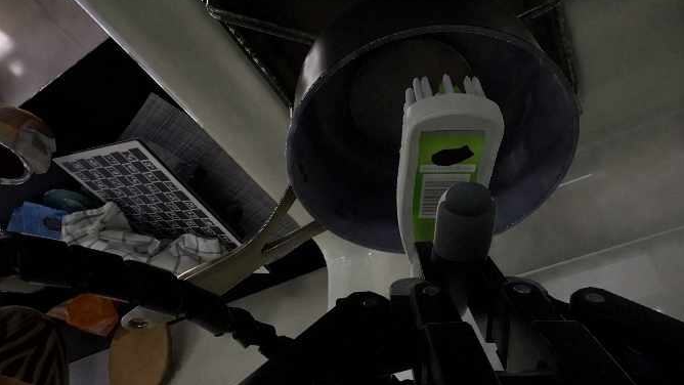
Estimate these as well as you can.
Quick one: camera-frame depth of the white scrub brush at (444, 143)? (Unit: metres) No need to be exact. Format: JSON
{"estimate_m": 0.15}
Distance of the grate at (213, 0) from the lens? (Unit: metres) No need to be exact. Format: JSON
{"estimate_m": 0.27}
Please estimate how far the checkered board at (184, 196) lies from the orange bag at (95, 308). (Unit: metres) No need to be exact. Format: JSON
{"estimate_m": 0.45}
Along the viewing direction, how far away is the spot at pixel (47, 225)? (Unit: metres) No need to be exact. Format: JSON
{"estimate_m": 0.67}
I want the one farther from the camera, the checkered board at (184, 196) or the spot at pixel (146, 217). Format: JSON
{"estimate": "spot at pixel (146, 217)"}
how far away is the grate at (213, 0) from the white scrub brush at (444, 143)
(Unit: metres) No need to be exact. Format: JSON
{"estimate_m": 0.20}
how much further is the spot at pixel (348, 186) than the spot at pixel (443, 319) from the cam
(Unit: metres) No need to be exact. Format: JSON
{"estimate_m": 0.21}
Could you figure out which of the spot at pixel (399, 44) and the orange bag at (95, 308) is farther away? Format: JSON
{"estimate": "orange bag at (95, 308)"}
